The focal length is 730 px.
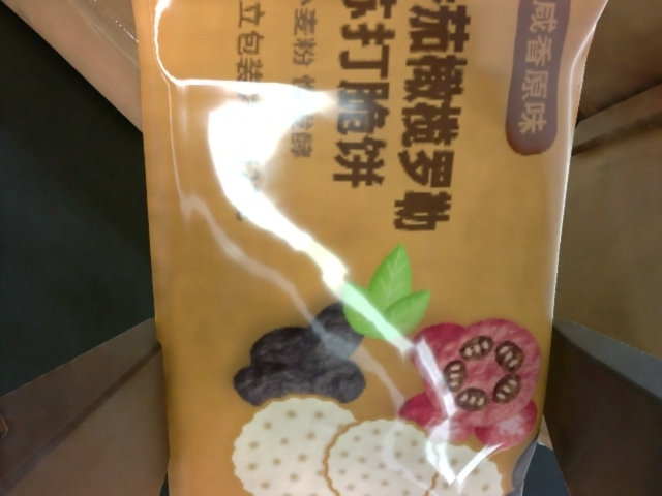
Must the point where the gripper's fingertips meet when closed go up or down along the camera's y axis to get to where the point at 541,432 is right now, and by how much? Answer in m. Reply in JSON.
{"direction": "down", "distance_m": 0.042}

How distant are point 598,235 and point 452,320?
225 mm

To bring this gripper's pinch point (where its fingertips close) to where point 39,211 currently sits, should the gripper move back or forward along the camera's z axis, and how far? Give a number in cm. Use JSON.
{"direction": "forward", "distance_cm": 20.6}

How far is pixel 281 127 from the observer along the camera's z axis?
82 mm

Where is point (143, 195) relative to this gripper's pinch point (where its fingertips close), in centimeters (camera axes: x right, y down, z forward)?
(-8.8, -3.9, 22.1)

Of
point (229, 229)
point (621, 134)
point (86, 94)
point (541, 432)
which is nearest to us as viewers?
point (229, 229)

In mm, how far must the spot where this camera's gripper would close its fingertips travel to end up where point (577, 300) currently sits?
189

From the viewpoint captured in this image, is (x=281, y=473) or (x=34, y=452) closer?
(x=34, y=452)

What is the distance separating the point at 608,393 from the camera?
0.281 feet

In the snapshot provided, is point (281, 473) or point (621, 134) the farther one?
point (621, 134)

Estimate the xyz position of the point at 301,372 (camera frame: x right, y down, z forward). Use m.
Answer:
(-0.004, 0.016, 0.094)

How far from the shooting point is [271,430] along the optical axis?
0.319 feet

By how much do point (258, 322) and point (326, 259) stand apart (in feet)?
0.040

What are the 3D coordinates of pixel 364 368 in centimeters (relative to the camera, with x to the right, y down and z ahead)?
(0.4, 1.5, 9.4)

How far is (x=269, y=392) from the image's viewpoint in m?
0.095

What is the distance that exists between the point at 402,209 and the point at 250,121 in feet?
0.066

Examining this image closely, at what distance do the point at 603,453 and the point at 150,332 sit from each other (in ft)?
0.193

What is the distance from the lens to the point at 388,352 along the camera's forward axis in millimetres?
93

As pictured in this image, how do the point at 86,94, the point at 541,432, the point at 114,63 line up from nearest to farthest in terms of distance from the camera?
1. the point at 541,432
2. the point at 114,63
3. the point at 86,94

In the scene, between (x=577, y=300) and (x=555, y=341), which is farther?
(x=577, y=300)

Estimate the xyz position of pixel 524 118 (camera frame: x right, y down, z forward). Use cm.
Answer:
(2.2, -1.5, 8.4)

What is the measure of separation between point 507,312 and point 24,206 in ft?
0.887

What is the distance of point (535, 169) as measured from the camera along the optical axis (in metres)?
0.087

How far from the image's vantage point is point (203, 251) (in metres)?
0.087

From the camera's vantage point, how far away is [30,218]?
0.315 m

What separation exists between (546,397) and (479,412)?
0.013 meters

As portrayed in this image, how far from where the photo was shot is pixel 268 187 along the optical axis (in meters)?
0.084
